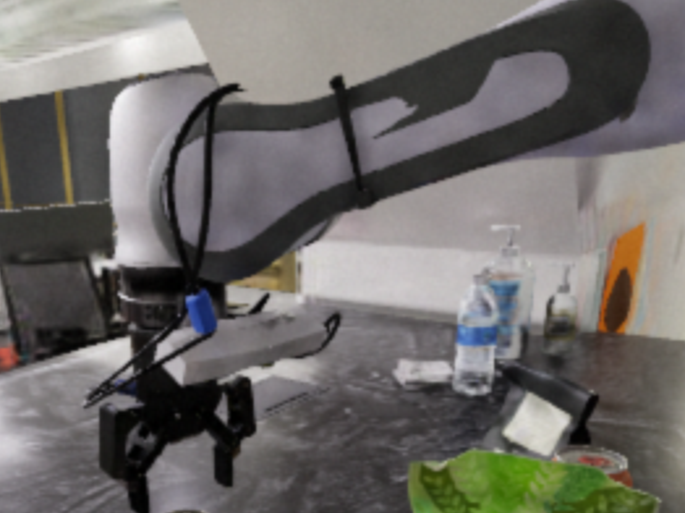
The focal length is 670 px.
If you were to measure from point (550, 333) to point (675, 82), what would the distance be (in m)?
1.167

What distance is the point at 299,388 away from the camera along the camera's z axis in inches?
49.61

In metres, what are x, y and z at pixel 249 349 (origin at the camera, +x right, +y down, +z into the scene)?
(-0.066, 0.066, 0.472)

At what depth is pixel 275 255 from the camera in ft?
1.317

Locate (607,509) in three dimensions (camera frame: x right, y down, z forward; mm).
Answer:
(186, 186, 517)

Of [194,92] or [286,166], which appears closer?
[286,166]

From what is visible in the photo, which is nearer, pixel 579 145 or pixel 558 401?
pixel 579 145

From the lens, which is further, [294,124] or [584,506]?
[584,506]

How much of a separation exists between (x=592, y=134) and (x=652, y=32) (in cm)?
4.8

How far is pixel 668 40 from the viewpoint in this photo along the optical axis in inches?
15.57

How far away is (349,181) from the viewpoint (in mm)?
388

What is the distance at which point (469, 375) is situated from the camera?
4.109 feet

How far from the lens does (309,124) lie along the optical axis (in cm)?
38.7

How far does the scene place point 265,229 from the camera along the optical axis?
39.1cm

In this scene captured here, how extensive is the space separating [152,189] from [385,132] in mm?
135

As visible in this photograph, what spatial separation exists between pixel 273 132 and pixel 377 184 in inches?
2.48

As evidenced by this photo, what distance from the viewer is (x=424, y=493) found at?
1.795 feet
